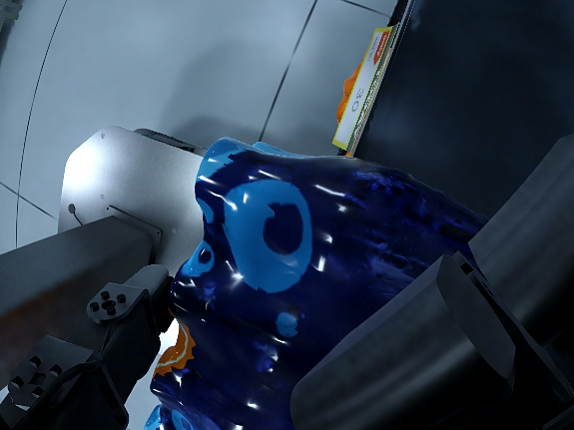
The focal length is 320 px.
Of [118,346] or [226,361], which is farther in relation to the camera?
[226,361]

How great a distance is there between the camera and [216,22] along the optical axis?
981 mm

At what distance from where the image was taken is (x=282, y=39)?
966 mm

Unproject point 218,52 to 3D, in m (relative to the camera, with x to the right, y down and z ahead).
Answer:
(-0.246, -0.575, 1.003)

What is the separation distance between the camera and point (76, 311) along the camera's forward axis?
462 mm

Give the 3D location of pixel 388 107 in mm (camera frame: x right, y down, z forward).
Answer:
(63, -67, 182)

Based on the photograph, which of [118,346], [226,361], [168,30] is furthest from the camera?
[168,30]

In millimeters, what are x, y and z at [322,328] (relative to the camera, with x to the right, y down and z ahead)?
(12, 39, 102)

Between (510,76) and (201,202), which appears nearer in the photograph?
(201,202)

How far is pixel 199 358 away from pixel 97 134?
762mm

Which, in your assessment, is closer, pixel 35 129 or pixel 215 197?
pixel 215 197

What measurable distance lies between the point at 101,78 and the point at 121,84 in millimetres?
123

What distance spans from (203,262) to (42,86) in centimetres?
166.7

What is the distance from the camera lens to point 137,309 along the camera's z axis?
0.114 meters

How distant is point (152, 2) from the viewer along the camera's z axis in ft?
3.256

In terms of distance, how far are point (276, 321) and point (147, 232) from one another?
0.671 metres

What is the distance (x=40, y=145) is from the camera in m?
1.188

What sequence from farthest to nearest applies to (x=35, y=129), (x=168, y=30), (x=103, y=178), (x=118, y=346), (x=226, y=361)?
1. (x=35, y=129)
2. (x=168, y=30)
3. (x=103, y=178)
4. (x=226, y=361)
5. (x=118, y=346)

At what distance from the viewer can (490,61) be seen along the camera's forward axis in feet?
0.540

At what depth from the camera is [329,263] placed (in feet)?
0.317

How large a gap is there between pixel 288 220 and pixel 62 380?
0.084 m

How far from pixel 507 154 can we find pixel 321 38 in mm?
949

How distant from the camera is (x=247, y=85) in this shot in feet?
3.325
